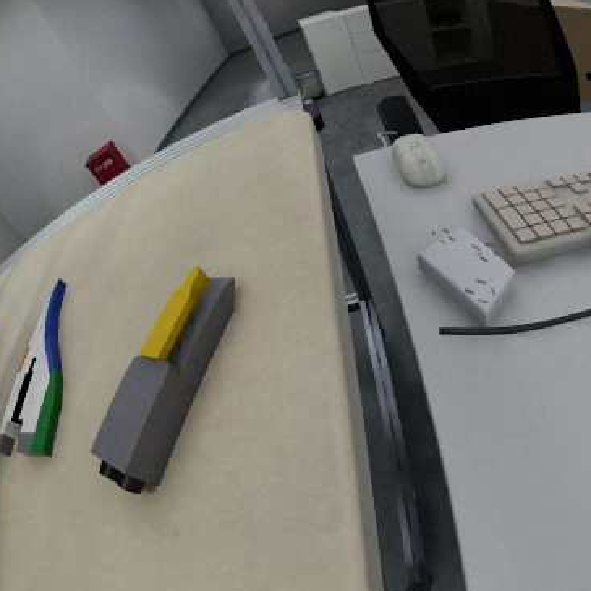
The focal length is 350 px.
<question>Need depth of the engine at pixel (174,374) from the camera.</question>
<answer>166 millimeters.</answer>
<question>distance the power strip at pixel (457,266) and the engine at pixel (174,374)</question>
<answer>249 millimeters.</answer>
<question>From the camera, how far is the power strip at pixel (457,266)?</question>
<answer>292 millimeters.</answer>
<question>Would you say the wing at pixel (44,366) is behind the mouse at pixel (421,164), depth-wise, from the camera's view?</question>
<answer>Nope.</answer>
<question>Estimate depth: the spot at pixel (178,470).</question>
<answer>153 millimeters.</answer>
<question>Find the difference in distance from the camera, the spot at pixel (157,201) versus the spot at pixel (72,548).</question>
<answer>230 millimeters.</answer>
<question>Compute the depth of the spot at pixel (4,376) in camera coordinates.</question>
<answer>300 millimeters.</answer>
